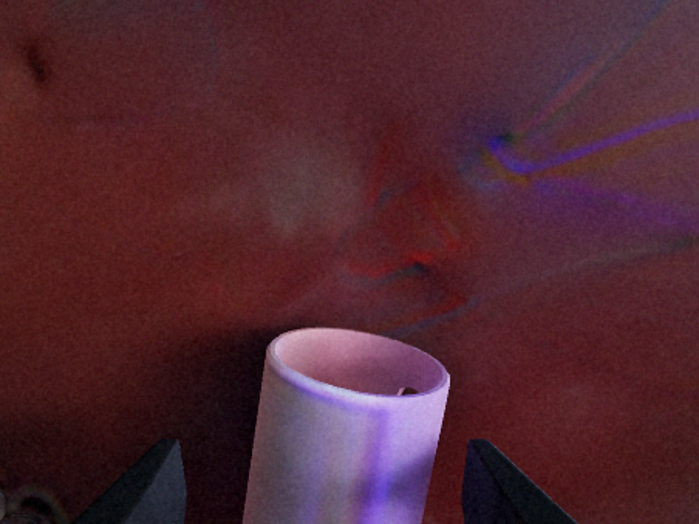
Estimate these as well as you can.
the surface at (364, 373) depth estimate (cm) = 12
the pink cylinder @ (342, 411) range from camera (cm) = 9
the surface at (359, 362) depth from viewpoint (cm) = 12
